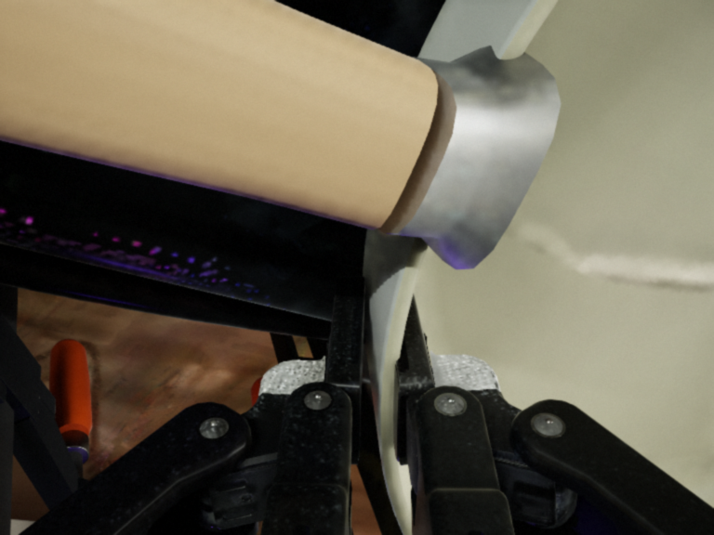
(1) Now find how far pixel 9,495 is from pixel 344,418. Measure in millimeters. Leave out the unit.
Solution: 262
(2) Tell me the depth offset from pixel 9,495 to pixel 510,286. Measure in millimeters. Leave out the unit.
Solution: -119
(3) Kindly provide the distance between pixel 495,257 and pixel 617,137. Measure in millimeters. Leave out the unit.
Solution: 44
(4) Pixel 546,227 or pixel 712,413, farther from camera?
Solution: pixel 712,413
